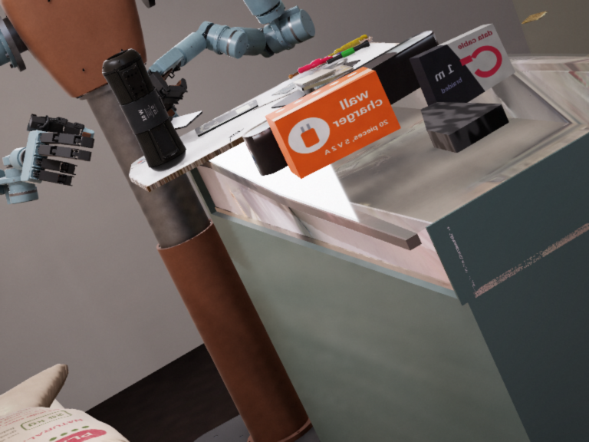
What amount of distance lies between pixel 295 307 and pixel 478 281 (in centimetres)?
93.8

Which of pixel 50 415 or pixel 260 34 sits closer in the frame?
pixel 50 415

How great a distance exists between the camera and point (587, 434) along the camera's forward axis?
232.5 cm

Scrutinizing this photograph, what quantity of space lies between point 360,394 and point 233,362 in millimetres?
886

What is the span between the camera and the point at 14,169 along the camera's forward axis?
3.44 meters

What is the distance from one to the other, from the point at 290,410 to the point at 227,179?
940mm

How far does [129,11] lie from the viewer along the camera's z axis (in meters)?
3.64

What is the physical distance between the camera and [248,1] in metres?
3.75

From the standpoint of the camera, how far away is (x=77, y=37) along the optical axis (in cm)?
360.9

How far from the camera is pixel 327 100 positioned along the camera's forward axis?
2.73 meters

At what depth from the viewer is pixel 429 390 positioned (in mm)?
2608

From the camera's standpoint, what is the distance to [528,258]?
225.8cm

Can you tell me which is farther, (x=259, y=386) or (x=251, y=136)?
(x=259, y=386)

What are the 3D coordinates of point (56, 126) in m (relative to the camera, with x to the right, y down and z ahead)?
(-0.502, -0.200, 3.293)

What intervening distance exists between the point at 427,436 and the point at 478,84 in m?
0.62

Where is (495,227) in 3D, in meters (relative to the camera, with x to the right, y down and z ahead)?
(0.288, 0.009, 2.234)

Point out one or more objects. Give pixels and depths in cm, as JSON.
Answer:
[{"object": "black cylindrical speaker", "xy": [170, 146], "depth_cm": 323.5}]

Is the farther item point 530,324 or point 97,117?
point 97,117
